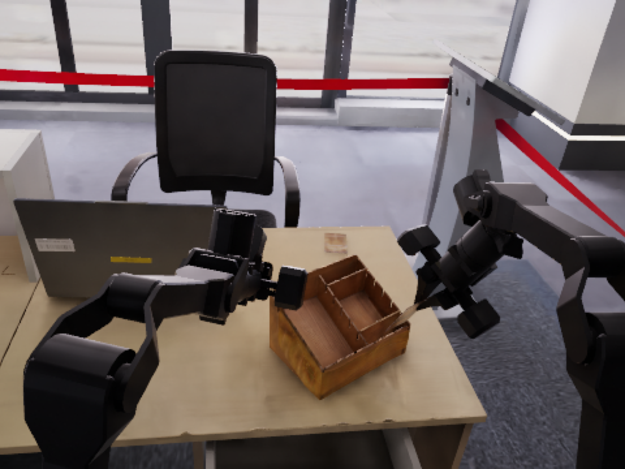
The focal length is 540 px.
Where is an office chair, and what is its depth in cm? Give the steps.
Pixel: (211, 119)
Edge pixels: (207, 190), (229, 52)
Size in pixels = sqrt((229 - 207)^2 + (190 - 52)^2) = 140 px
Real size: about 50.4 cm
Distance from the camera = focal length * real size / size in pixels = 540 * 50.4 / 140 = 194.4 cm
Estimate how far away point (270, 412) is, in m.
0.869
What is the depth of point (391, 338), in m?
0.948
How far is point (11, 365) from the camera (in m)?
0.919
